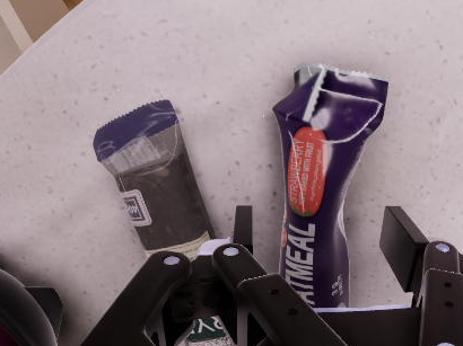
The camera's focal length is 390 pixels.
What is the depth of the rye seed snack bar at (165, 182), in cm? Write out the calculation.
True size ≈ 3.7 cm
Edges: (122, 197), (194, 173)
Size in the image = √((194 - 122)² + (197 - 173)²) = 76 px
Depth = focal length × true size / size in the image = 390 × 3.7 / 76 = 19.0 cm
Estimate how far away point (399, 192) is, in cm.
19.0
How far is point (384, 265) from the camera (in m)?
0.204
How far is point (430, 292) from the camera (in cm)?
8.9
